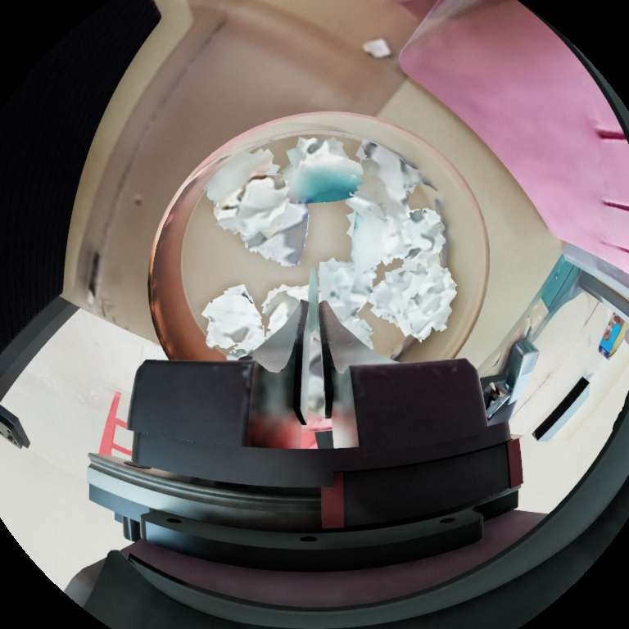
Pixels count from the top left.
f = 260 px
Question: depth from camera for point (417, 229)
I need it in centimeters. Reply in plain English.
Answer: From the lens, point (417, 229) is about 23.0 cm away.

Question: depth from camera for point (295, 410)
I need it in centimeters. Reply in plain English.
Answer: From the lens, point (295, 410) is about 8.6 cm away.

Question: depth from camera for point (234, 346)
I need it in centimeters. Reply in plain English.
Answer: From the lens, point (234, 346) is about 27.4 cm away.

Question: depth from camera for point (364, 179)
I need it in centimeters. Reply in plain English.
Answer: From the lens, point (364, 179) is about 18.7 cm away.

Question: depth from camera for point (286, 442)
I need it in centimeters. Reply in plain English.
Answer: From the lens, point (286, 442) is about 6.4 cm away.

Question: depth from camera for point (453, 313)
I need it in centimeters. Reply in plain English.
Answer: From the lens, point (453, 313) is about 24.5 cm away.

